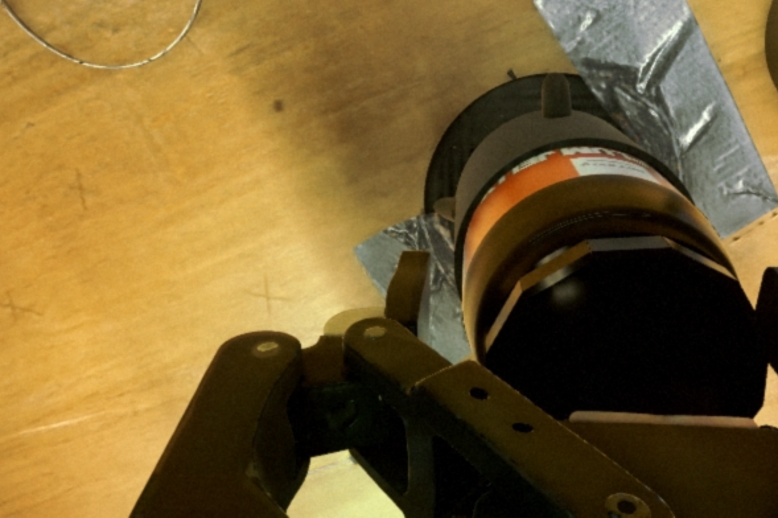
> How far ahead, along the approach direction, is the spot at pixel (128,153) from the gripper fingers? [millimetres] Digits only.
88
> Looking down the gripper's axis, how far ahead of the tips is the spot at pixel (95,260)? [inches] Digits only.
3.3
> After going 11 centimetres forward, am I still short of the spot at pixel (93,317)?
nope
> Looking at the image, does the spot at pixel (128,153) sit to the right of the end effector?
nope
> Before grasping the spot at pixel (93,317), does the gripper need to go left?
yep
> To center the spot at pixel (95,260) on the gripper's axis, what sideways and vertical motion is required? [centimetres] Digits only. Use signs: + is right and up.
[-19.4, -3.6]
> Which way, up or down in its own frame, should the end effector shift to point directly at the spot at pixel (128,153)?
up
